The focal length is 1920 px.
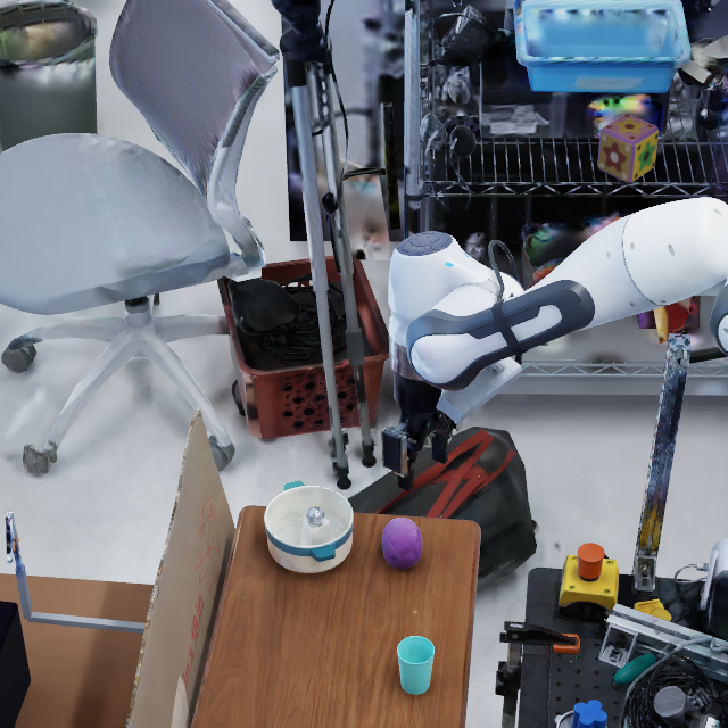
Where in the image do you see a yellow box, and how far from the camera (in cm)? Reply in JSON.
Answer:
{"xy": [601, 578], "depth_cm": 265.7}

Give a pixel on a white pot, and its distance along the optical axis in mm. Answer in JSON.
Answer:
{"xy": [290, 518], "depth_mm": 2752}

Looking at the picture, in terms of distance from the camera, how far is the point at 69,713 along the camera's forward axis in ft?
8.652

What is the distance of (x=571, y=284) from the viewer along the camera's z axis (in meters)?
2.135

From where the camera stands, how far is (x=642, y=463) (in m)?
3.950

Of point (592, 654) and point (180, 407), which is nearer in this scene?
point (592, 654)

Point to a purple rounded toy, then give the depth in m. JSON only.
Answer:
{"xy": [396, 545], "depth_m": 2.654}

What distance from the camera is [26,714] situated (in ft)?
8.649

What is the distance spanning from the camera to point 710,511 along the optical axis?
3839mm

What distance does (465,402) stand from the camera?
2.354m

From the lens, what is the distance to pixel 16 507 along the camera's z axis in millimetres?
3862

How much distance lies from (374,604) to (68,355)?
177.1 centimetres

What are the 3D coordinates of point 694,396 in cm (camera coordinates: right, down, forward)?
(70.8, 6.9, 411.3)

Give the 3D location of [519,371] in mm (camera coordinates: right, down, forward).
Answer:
(196, 9, 2423)

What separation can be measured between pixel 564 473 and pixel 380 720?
4.993ft

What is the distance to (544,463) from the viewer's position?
3.952 m

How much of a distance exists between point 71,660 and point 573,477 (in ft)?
4.870

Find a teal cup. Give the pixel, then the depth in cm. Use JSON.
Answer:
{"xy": [420, 672], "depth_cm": 247.5}

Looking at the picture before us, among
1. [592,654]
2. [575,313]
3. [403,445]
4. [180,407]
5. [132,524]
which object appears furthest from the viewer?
[180,407]

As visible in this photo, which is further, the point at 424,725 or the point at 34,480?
the point at 34,480

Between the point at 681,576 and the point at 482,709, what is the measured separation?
1.698ft
